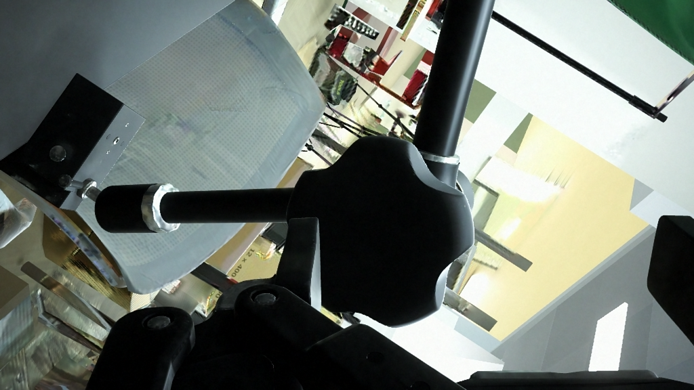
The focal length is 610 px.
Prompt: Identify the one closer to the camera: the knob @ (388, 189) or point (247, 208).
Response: the knob @ (388, 189)

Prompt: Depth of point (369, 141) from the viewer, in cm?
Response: about 22 centimeters

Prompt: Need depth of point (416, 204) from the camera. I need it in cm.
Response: about 21 centimeters

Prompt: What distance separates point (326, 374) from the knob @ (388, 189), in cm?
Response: about 13 centimeters

